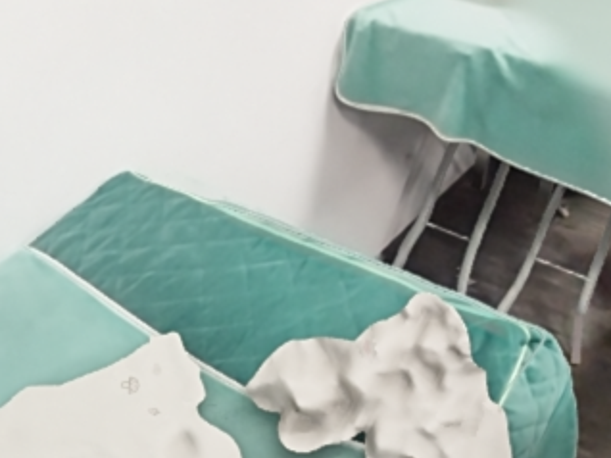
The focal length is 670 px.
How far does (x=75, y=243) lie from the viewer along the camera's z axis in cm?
75.5

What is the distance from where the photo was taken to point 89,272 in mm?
708

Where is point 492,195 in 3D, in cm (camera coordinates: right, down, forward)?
(45.3, -8.4, 157.5)

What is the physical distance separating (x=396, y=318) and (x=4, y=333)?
39.4 cm

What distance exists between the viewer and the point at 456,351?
52.9 cm

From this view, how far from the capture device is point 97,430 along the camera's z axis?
520 mm

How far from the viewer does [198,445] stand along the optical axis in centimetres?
51.0

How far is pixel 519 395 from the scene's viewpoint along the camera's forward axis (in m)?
0.573

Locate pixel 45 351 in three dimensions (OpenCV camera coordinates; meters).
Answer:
(-0.257, 0.112, 0.612)

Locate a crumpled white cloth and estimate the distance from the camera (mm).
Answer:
(375, 391), 510 mm

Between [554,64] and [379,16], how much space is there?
1.131ft

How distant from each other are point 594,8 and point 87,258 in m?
1.208

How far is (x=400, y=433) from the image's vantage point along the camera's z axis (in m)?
0.501

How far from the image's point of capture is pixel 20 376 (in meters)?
0.586
